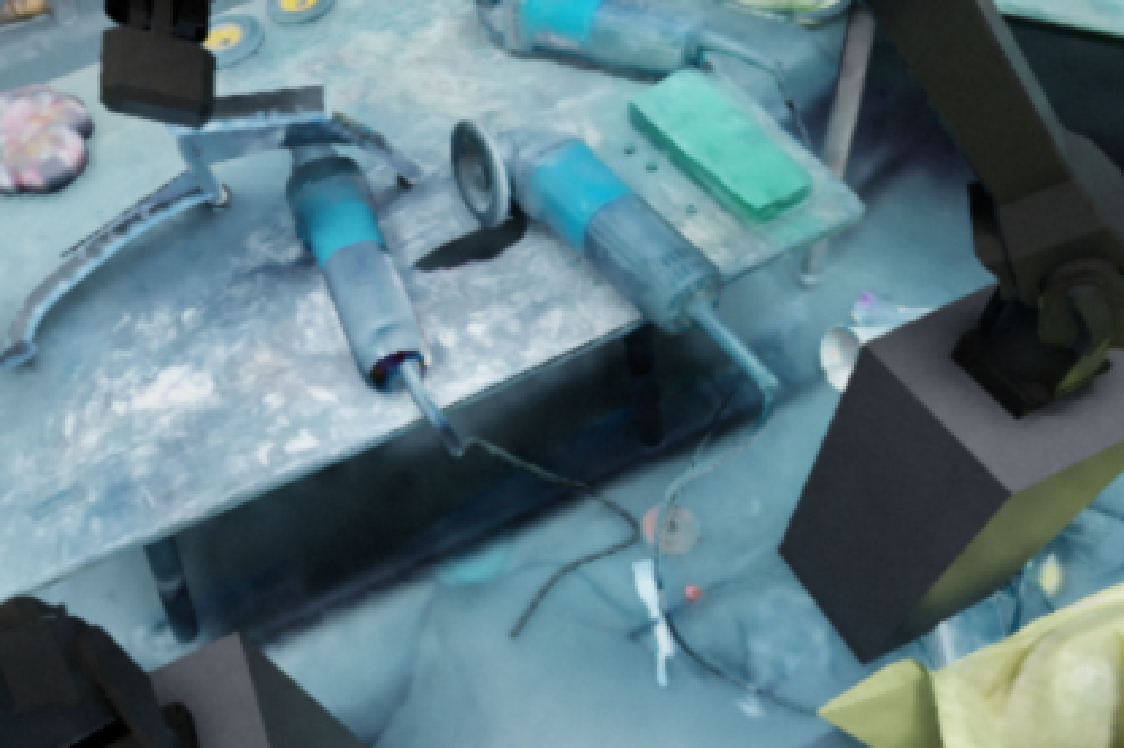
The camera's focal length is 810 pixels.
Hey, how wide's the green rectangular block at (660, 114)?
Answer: About 7.5 cm.
